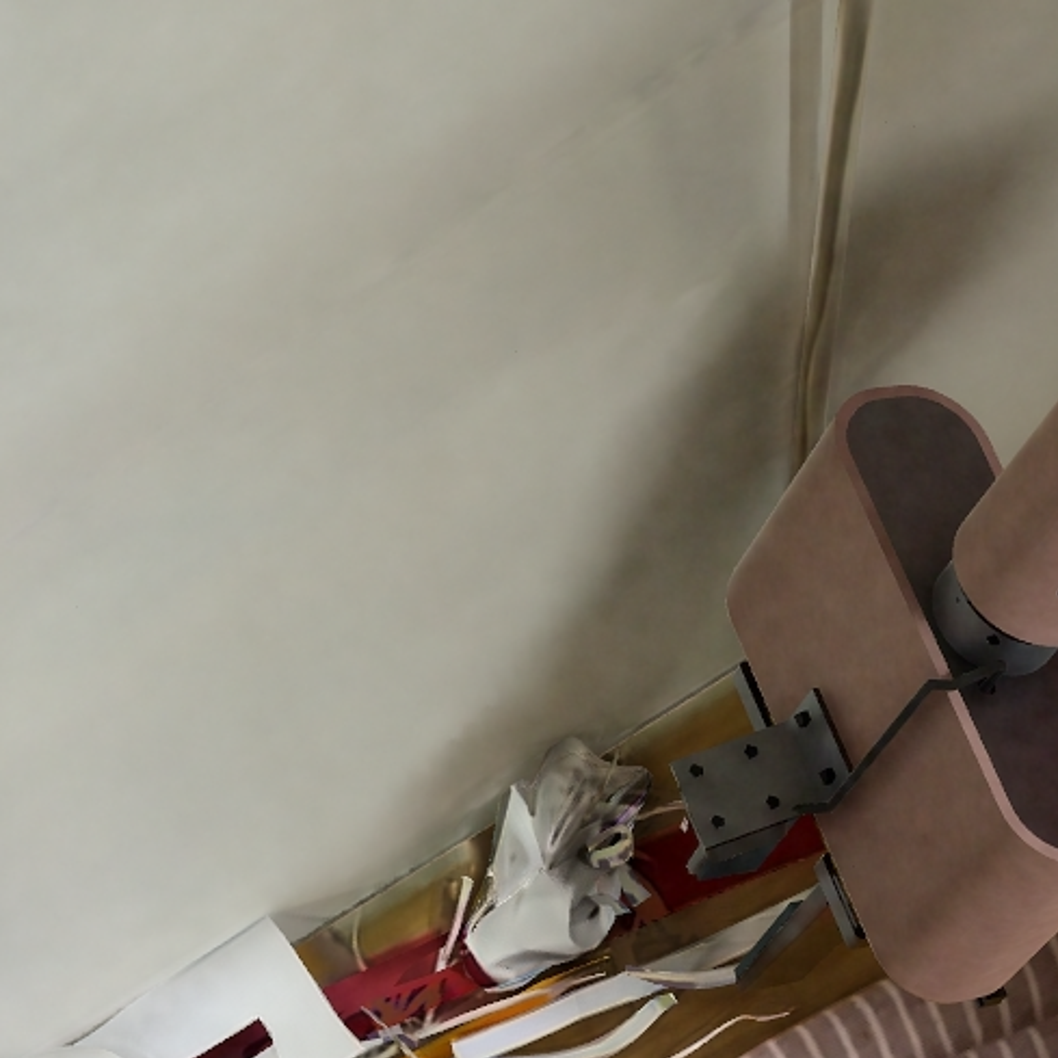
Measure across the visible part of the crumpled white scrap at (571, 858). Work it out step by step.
True size ≈ 6.9 cm
Edge pixels: (540, 973), (599, 758)
Size in the image = √((599 − 540)² + (973 − 758)²) = 223 px
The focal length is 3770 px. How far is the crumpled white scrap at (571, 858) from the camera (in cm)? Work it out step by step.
Depth = focal length × true size ÷ size in the image = 3770 × 6.9 ÷ 223 = 116.7 cm
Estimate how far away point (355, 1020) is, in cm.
112.7
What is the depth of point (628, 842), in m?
1.12
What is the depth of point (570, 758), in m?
1.15
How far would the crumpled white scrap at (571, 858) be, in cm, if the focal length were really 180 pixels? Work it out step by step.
Depth = focal length × true size ÷ size in the image = 180 × 6.9 ÷ 223 = 5.6 cm
